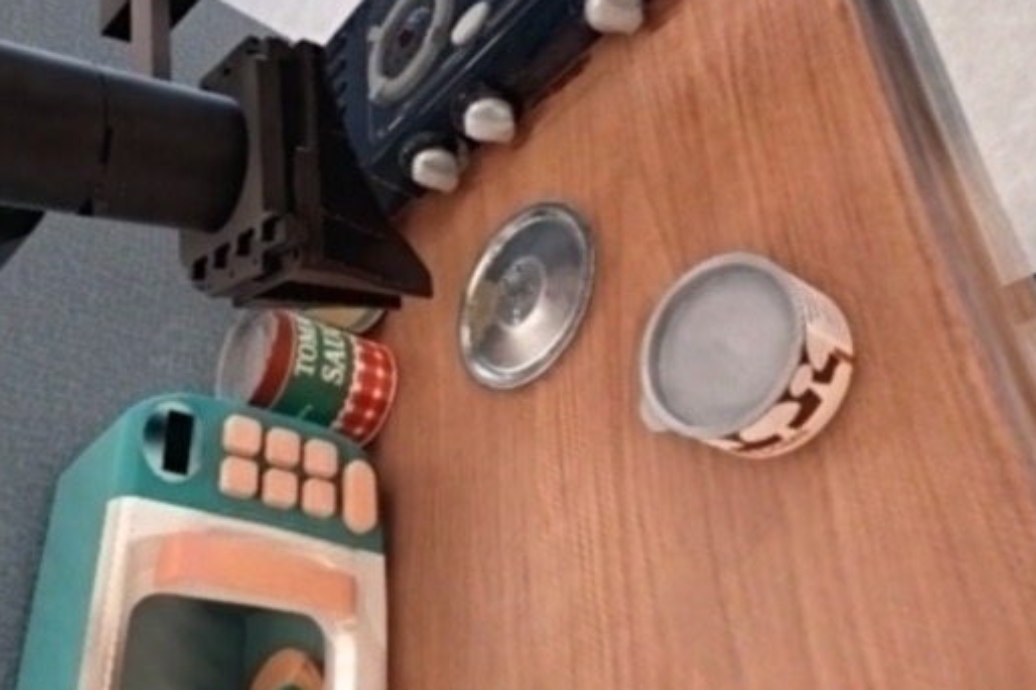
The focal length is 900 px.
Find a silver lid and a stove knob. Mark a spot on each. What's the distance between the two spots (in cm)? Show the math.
Silver lid: pixel (539, 257), depth ~ 45.0 cm
Stove knob: pixel (611, 3), depth ~ 43.5 cm
Gap across the image ~ 12.5 cm
Depth gap = 45.0 - 43.5 = 1.5 cm
Total distance = sqrt(gap across the image**2 + depth gap**2) = sqrt(12.5**2 + 1.5**2) = 12.6 cm
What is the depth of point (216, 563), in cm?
39.2
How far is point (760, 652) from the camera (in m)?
0.298
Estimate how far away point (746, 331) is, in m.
0.311
